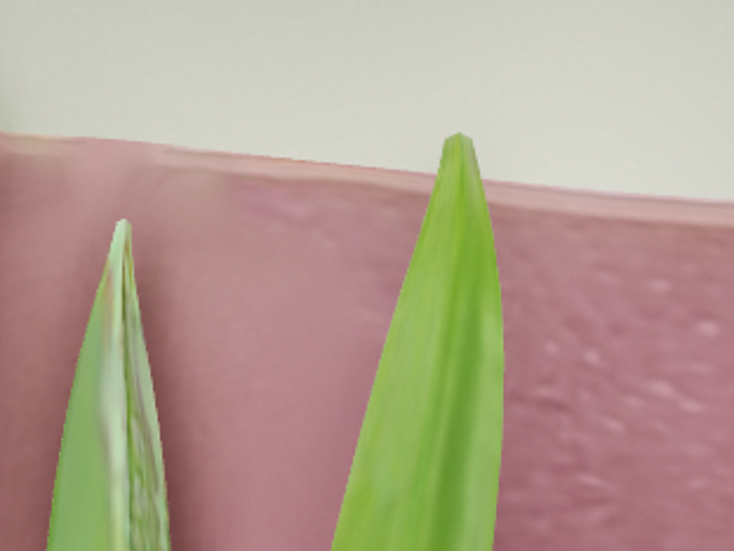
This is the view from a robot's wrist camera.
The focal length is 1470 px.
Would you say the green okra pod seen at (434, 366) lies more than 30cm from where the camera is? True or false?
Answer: False.
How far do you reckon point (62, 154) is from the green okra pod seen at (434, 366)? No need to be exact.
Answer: Approx. 12cm.
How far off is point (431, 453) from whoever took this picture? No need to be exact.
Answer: Approx. 20cm.
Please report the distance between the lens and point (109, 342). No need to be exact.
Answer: Approx. 26cm.
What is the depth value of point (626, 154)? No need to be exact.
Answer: Approx. 29cm.
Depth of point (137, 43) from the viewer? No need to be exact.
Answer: Approx. 31cm.
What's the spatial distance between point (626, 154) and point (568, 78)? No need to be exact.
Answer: Approx. 2cm.
